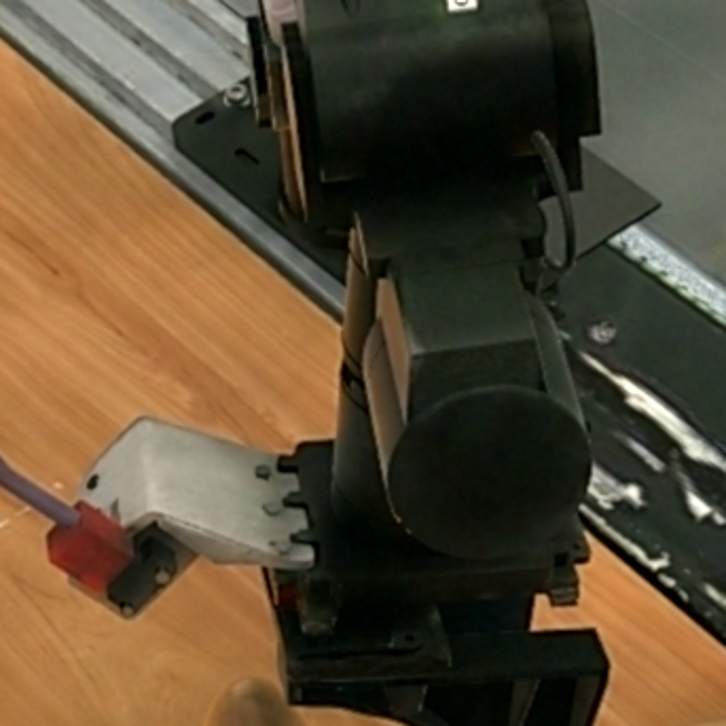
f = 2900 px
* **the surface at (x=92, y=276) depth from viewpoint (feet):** 4.2
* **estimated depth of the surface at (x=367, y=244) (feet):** 2.6
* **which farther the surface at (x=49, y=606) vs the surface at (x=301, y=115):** surface at (x=49, y=606)
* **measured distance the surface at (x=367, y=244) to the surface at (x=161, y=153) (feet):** 1.8
